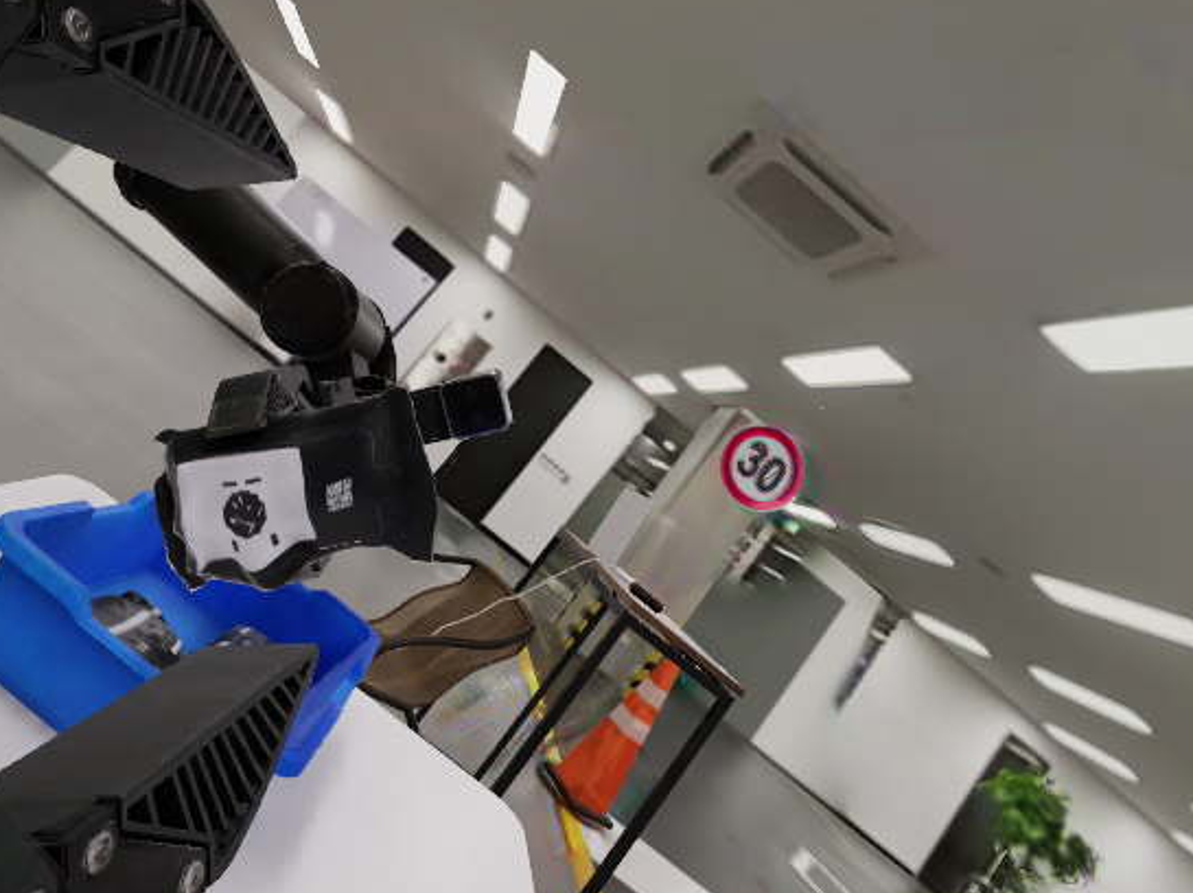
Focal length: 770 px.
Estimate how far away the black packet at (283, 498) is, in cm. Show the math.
Real size ~ 14.2 cm
Edges: (160, 522), (433, 471)
Size in pixels = sqrt((433 - 160)**2 + (522 - 471)**2) = 278 px
Distance = focal length * real size / size in pixels = 770 * 14.2 / 278 = 39.3 cm
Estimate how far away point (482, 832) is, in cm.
73.5
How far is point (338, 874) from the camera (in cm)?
52.7
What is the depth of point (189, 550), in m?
0.376
